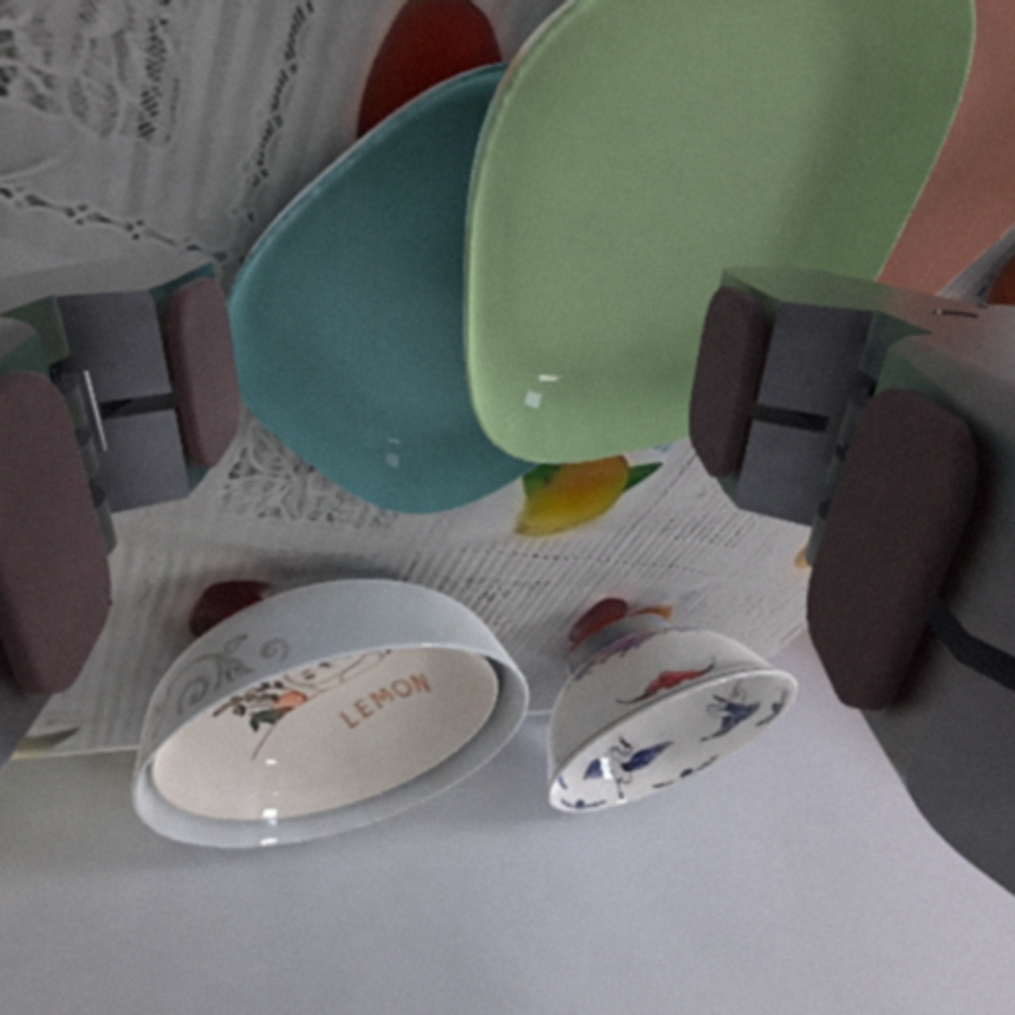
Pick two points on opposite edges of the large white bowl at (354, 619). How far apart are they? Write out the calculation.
Actual span ≈ 16.8 cm
Opposite edges: (135, 765), (507, 653)
Apparent span = √((507 − 135)² + (765 − 653)²) = 388 px
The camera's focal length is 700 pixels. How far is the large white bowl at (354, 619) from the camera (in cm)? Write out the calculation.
Distance from the camera = focal length × actual span / apparent span = 700 × 16.8 / 388 = 30.3 cm
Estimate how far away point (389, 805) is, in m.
0.442
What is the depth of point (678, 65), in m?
0.188
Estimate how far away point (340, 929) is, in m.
0.433
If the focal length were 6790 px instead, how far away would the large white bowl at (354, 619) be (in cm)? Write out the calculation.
Distance from the camera = focal length × actual span / apparent span = 6790 × 16.8 / 388 = 294.0 cm
